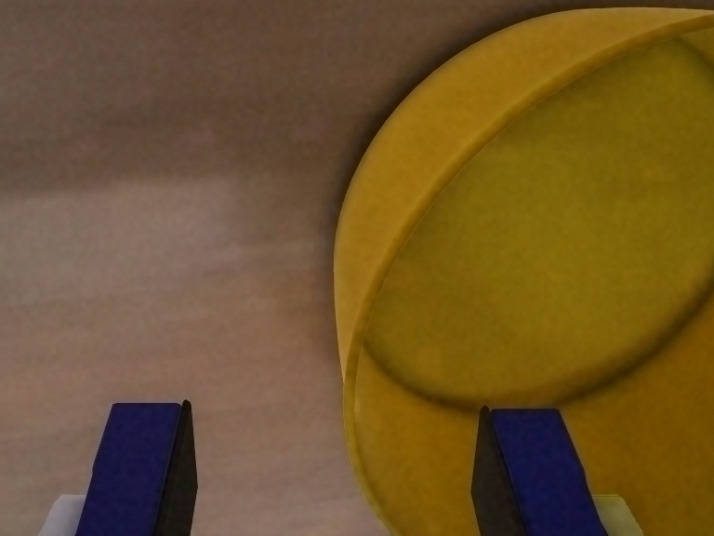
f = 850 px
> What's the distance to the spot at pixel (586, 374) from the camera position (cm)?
21.5 cm, roughly.
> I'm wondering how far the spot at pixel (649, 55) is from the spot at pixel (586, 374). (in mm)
Around 80 mm.
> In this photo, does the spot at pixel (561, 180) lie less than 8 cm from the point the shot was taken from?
No
